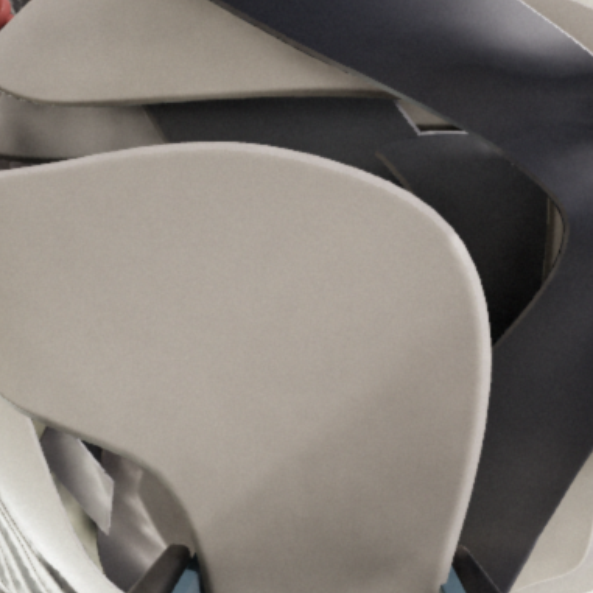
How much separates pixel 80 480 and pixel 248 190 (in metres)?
0.117

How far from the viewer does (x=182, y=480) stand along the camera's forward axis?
0.185ft

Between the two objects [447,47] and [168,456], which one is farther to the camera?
[447,47]

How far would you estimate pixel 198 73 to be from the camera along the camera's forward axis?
0.298ft

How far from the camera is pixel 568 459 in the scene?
0.083 metres

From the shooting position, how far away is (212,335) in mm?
55

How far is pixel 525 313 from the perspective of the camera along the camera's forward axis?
0.276 ft

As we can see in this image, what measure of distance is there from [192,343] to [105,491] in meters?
0.095

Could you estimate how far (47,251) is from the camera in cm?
5.7

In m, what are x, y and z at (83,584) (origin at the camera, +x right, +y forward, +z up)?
(-0.081, 0.126, -0.106)

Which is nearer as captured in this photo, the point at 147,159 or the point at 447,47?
the point at 147,159

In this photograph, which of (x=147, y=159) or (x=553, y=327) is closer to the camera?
(x=147, y=159)

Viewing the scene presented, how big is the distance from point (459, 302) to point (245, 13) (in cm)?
7.9

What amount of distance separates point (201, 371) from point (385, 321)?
0.95 inches

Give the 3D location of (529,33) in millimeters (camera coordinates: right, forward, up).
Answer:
(50, 75, 58)

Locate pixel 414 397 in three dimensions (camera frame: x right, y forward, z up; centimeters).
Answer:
(1.5, 5.2, -1.3)

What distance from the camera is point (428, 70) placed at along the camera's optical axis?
79 millimetres

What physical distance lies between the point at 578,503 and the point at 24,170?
6.50 inches

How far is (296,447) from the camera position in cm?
5.4

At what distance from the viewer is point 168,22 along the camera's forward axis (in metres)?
0.092

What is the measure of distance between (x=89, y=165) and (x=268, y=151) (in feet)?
0.085
